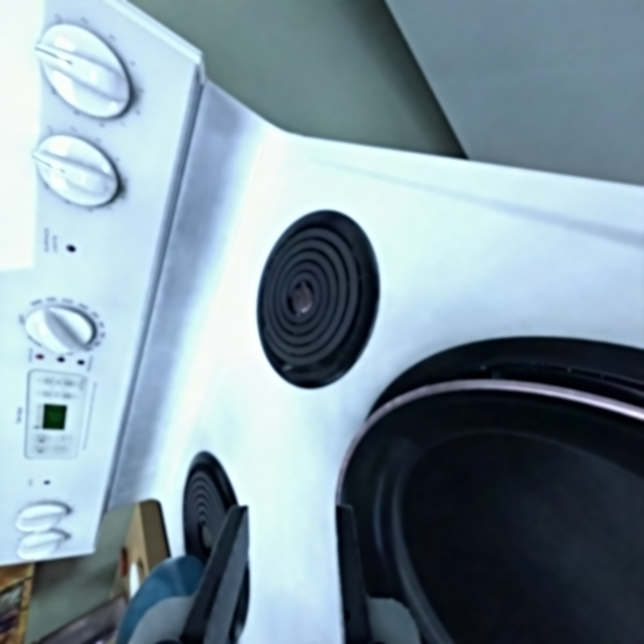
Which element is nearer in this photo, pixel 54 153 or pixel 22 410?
pixel 54 153

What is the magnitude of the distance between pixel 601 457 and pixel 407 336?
0.11 metres

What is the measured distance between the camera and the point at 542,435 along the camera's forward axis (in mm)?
124

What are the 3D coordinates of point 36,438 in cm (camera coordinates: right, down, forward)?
(-36.6, 14.9, 32.3)

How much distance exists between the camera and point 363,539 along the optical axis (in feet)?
0.56

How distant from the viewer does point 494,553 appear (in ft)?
0.45

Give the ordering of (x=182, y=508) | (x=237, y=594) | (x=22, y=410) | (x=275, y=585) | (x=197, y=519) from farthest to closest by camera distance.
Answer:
1. (x=182, y=508)
2. (x=197, y=519)
3. (x=22, y=410)
4. (x=275, y=585)
5. (x=237, y=594)

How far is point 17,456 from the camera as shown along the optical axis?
0.33 meters

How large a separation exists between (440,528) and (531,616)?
47mm

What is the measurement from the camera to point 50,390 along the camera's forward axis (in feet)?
0.98

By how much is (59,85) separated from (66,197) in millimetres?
79

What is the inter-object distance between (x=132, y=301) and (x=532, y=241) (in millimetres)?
360

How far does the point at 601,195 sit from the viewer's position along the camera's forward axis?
0.12 metres

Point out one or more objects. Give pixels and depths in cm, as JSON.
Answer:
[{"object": "stove knob", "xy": [52, 514], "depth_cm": 37.6}, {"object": "white knob", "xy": [73, 334], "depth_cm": 27.0}]

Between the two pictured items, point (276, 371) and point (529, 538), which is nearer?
point (529, 538)

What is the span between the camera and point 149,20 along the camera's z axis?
19.1 centimetres

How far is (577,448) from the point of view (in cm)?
11.5

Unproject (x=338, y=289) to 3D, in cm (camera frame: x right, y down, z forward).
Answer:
(1.6, -3.2, 24.5)
